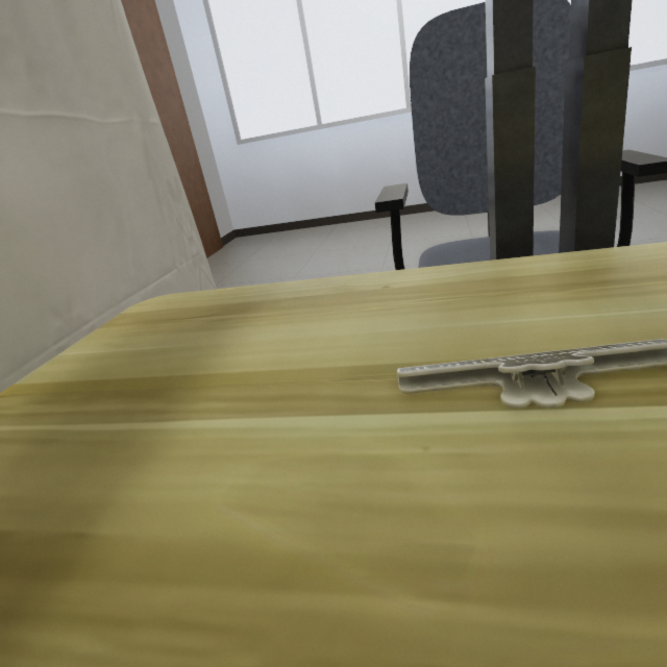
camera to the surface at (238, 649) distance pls 14.4 cm
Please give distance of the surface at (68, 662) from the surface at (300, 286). 36.2 cm
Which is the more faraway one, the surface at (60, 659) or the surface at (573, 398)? the surface at (573, 398)
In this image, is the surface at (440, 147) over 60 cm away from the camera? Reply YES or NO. YES
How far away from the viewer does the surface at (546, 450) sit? 19.9 cm
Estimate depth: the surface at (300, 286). 47.0 cm
